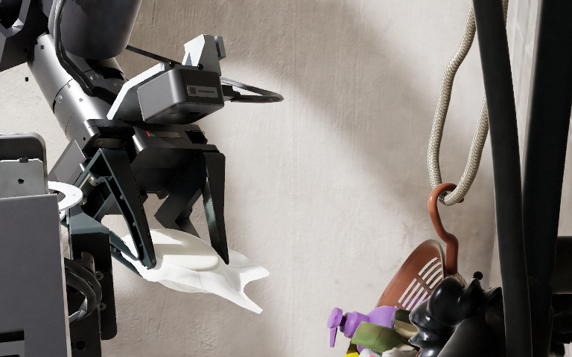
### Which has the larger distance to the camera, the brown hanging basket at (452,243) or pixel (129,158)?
That's the brown hanging basket at (452,243).

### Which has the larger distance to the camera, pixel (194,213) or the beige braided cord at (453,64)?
That's pixel (194,213).

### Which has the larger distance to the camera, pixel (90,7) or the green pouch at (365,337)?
That's the green pouch at (365,337).

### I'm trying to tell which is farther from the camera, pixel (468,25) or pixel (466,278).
Pixel (466,278) sits farther back.

